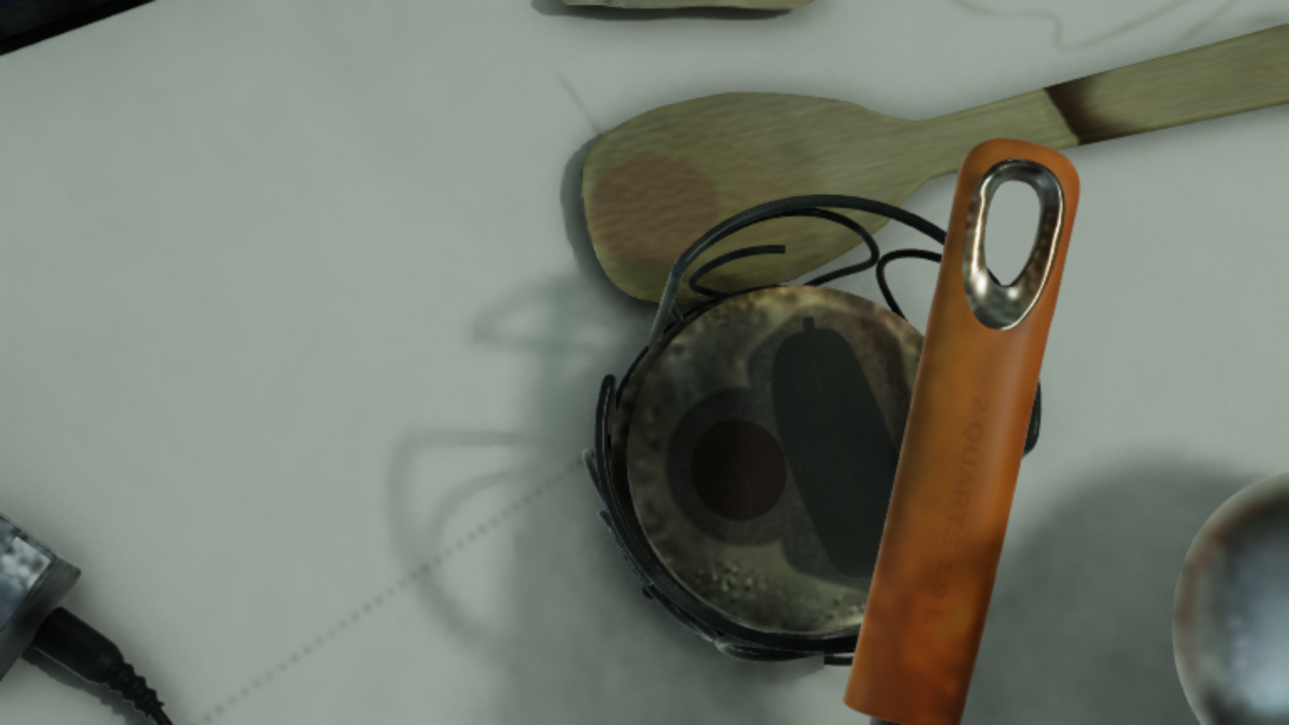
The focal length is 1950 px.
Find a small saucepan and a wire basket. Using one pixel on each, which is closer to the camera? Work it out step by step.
Small saucepan: at (910, 608), depth ≈ 44.4 cm
Wire basket: at (608, 395), depth ≈ 50.5 cm
Depths: 44.4 < 50.5
Closer: small saucepan
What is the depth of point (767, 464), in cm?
54.8
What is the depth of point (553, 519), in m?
0.583
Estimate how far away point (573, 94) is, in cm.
61.5
